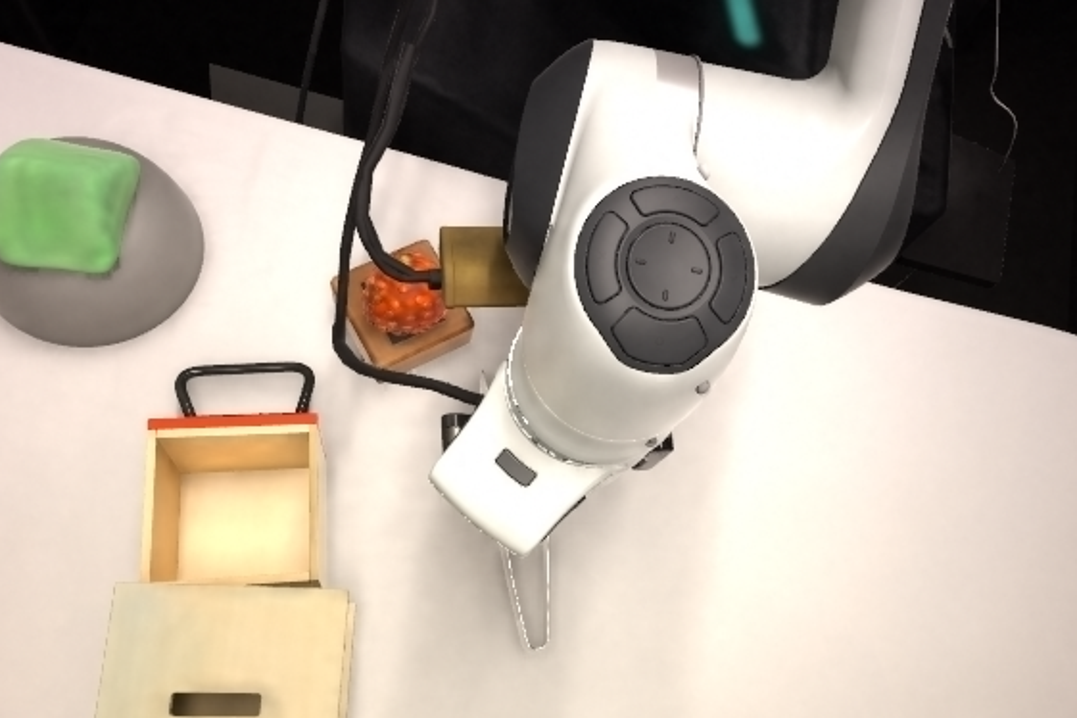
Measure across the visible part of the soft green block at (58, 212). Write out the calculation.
True size ≈ 9.1 cm
Edges: (48, 268), (71, 144)
Apparent size = sqrt((71 - 48)^2 + (268 - 144)^2) = 126 px
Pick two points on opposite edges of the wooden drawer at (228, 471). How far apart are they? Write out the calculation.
True size ≈ 12.1 cm
Edges: (146, 469), (326, 475)
Apparent size = sqrt((326 - 146)^2 + (475 - 469)^2) = 180 px
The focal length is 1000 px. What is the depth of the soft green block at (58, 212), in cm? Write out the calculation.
Distance from the camera = focal length * true size / apparent size = 1000 * 9.1 / 126 = 72.2 cm
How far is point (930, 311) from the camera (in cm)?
95.4
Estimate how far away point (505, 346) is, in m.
0.853
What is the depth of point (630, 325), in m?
0.357
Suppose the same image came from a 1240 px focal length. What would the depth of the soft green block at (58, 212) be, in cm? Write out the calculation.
Distance from the camera = focal length * true size / apparent size = 1240 * 9.1 / 126 = 89.6 cm
